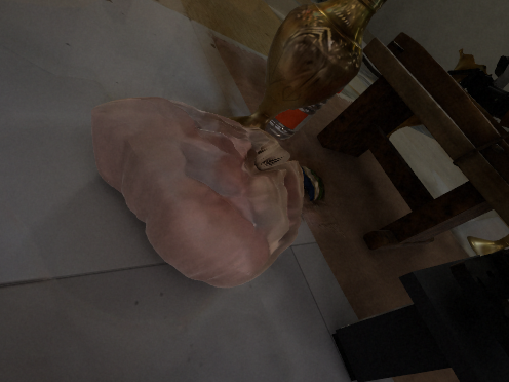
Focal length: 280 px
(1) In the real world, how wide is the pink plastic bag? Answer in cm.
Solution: Roughly 19.2cm.
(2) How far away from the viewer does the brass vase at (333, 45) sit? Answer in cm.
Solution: It's about 31.3cm away.
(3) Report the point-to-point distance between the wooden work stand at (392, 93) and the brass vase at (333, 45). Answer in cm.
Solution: Roughly 34.5cm.
